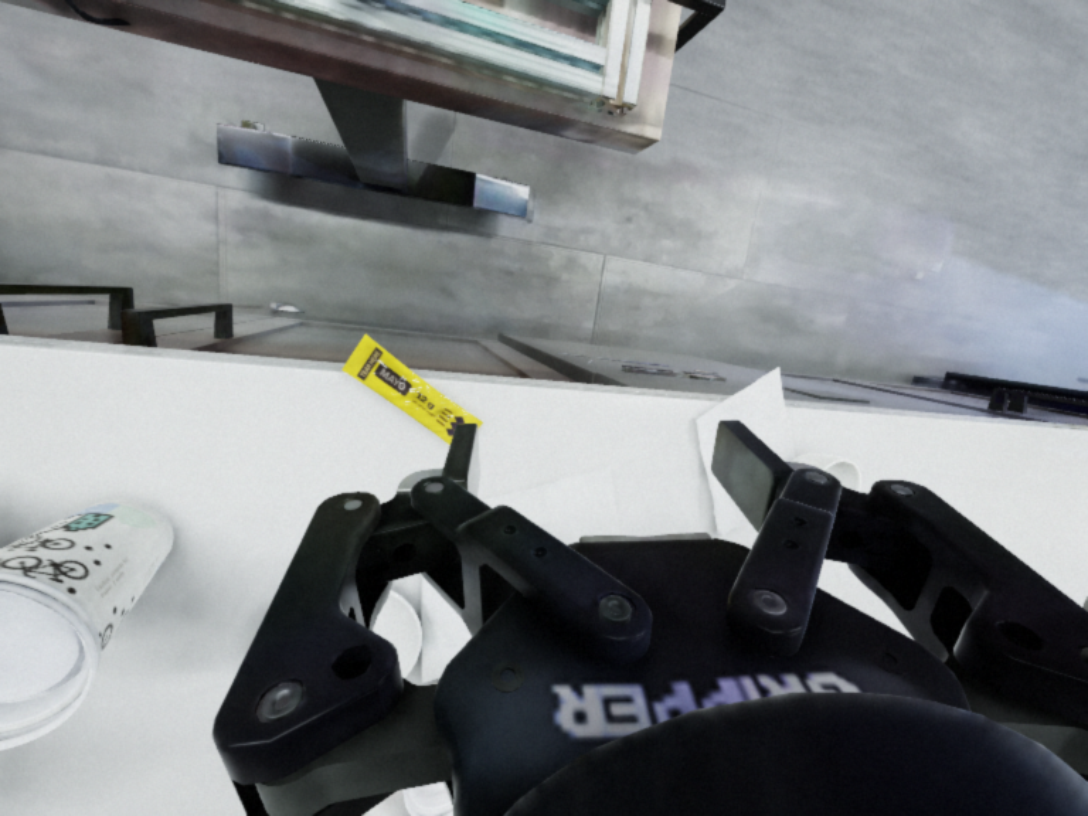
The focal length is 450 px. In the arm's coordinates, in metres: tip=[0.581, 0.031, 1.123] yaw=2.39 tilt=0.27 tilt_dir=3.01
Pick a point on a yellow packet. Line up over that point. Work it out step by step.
Yellow packet: pixel (373, 376)
Spot straight below the gripper: (437, 315)
Gap right in the picture: about -0.095 m
Gap up in the picture: about -0.008 m
Picture right, in the arm's axes = (cos(yaw), sin(yaw)) = (cos(2.39), sin(2.39)) = (-0.731, 0.683)
Picture up, in the arm's axes = (-sin(yaw), cos(yaw)) = (-0.683, -0.731)
Move = gap right * picture right + gap up * picture up = -0.095 * (-0.731, 0.683) + (-0.008) * (-0.683, -0.731) = (0.075, -0.059) m
Goal = tip + move = (0.581, 0.031) + (0.075, -0.059) = (0.656, -0.028) m
Distance to move = sqrt(0.075^2 + (-0.059)^2) = 0.095 m
Lined up before the move (within 0.02 m)? 0.095 >= 0.02, so no
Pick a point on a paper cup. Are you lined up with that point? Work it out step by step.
Paper cup: pixel (119, 547)
Spot straight below the gripper: (437, 315)
Gap right in the picture: about -0.242 m
Gap up in the picture: about -0.096 m
Picture right, in the arm's axes = (cos(yaw), sin(yaw)) = (cos(2.39), sin(2.39)) = (-0.731, 0.683)
Picture up, in the arm's axes = (-sin(yaw), cos(yaw)) = (-0.683, -0.731)
Move = gap right * picture right + gap up * picture up = -0.242 * (-0.731, 0.683) + (-0.096) * (-0.683, -0.731) = (0.242, -0.095) m
Goal = tip + move = (0.581, 0.031) + (0.242, -0.095) = (0.823, -0.064) m
Distance to move = sqrt(0.242^2 + (-0.095)^2) = 0.260 m
Lined up (within 0.02 m)? 0.260 >= 0.02, so no
